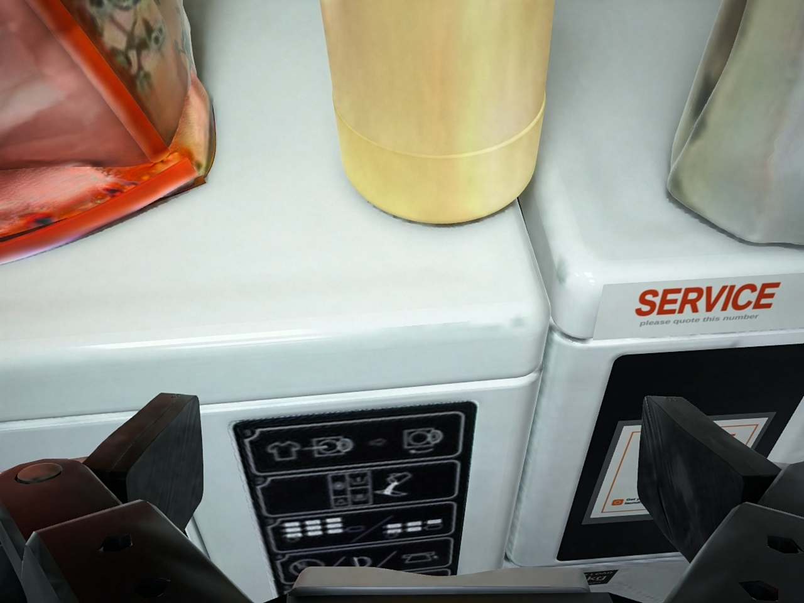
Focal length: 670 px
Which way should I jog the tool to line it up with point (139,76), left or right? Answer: left
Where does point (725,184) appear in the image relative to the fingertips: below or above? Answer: Above.
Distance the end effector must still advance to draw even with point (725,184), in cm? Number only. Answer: 13.9
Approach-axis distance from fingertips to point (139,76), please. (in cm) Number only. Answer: 17.0
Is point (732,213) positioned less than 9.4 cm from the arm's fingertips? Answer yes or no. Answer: No.
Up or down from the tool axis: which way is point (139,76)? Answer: up
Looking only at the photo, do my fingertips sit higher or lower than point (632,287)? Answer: Lower.
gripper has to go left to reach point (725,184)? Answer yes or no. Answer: No.
